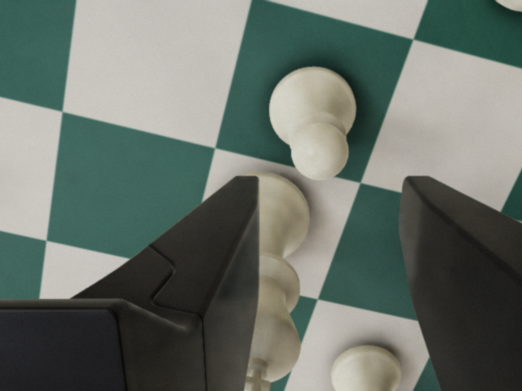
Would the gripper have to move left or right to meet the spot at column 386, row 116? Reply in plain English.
Aligning the TCP with the spot at column 386, row 116 requires a shift to the right.
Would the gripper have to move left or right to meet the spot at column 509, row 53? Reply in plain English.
Aligning the TCP with the spot at column 509, row 53 requires a shift to the right.
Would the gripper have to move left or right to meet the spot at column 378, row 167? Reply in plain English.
Aligning the TCP with the spot at column 378, row 167 requires a shift to the right.
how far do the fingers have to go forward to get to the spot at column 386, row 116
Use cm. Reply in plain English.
The approach depth from the fingertips to the spot at column 386, row 116 is about 5.2 cm.
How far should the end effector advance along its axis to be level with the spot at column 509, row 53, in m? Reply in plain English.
The fingertips would draw level with the spot at column 509, row 53 after a forward move of 0.052 m.
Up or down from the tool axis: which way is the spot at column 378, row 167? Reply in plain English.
In the gripper frame, pointing straight at the spot at column 378, row 167 requires the gripper to move down.
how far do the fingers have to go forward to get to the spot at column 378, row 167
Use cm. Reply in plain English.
The fingertips would draw level with the spot at column 378, row 167 after a forward move of 5.1 cm.
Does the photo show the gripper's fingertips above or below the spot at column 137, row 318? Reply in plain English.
The gripper's fingertips appear above the spot at column 137, row 318 in the photo.
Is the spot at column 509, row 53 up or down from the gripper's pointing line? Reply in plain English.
To aim directly at the spot at column 509, row 53, the end effector must shift, in its own frame, up.
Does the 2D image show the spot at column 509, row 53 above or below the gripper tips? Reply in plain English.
In the 2D image, the spot at column 509, row 53 is above the gripper tips.
